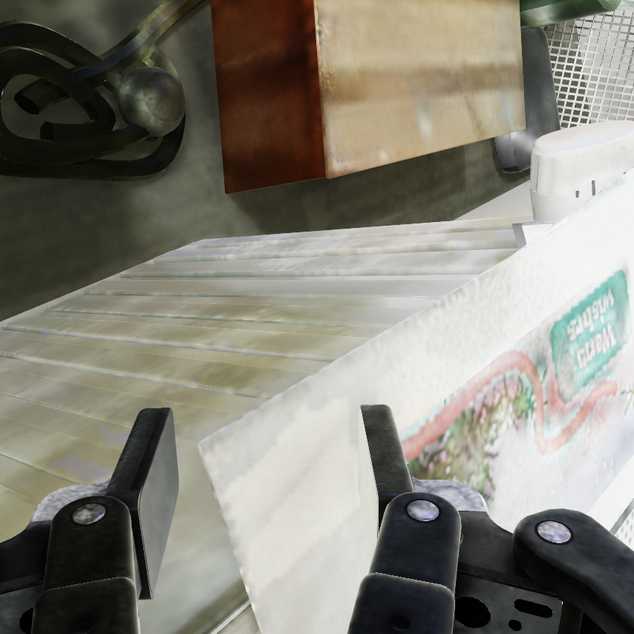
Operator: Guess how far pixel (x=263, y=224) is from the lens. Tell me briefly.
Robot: Depth: 86.8 cm.
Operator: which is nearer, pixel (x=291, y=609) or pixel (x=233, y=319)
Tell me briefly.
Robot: Pixel (x=291, y=609) sits closer.
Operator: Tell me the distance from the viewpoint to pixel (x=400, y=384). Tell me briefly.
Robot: I'd say 18.4 cm.
